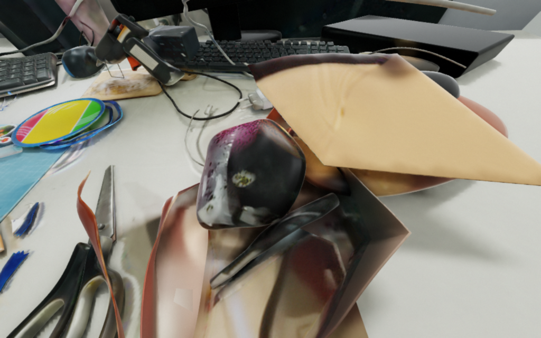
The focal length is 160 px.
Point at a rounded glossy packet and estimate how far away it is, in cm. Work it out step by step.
Location: (230, 188)
Endpoints: (246, 122), (254, 227)
Apparent size = sqrt((254 - 246)**2 + (227 - 122)**2) = 105 px
True size ~ 8.4 cm
Depth = focal length * true size / apparent size = 160 * 8.4 / 105 = 12.8 cm
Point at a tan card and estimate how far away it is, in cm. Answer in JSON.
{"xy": [412, 125], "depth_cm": 13.0}
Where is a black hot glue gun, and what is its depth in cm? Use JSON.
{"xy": [118, 39], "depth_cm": 25.6}
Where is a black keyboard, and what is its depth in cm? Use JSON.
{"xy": [34, 69], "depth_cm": 31.4}
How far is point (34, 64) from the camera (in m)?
0.32
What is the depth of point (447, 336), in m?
0.11
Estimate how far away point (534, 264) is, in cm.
13.8
